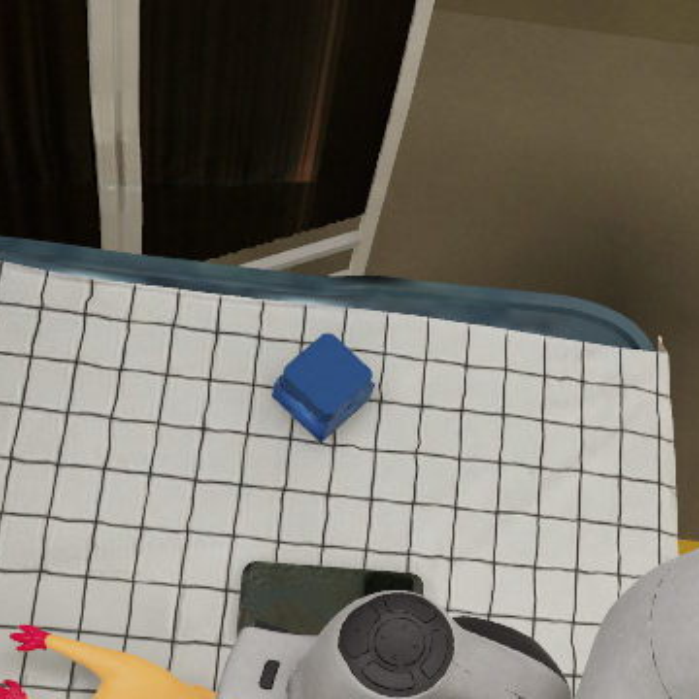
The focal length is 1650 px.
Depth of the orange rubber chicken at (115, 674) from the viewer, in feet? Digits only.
4.2
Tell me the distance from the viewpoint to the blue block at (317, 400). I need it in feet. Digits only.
4.6
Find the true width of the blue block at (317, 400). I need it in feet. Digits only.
0.3
